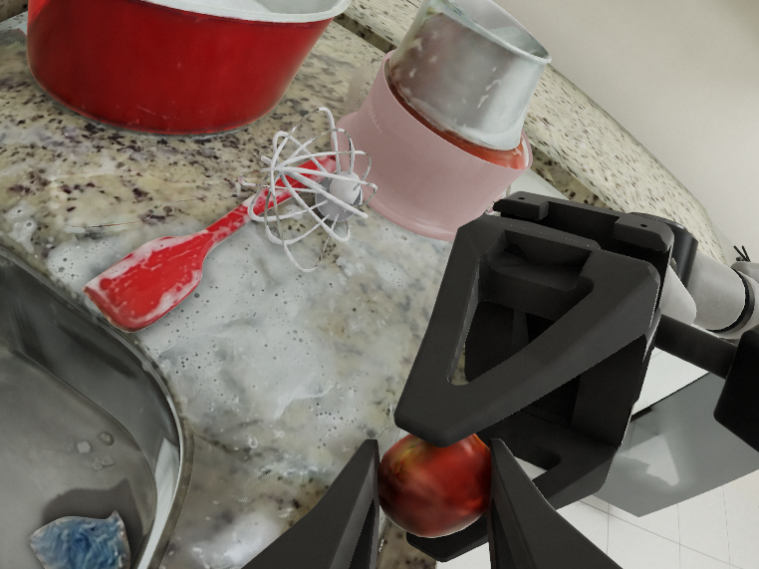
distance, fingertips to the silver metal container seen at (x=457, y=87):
365 millimetres.
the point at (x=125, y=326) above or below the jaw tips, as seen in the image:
Above.
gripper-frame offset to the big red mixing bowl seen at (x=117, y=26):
219 millimetres left, 137 millimetres up and 225 millimetres forward.
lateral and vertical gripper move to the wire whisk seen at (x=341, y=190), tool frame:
78 millimetres left and 19 millimetres down.
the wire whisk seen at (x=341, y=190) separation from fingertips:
312 millimetres.
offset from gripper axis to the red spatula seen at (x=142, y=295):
182 millimetres left and 34 millimetres down.
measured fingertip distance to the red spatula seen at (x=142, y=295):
238 millimetres.
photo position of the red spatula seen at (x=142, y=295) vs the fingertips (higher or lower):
Higher.
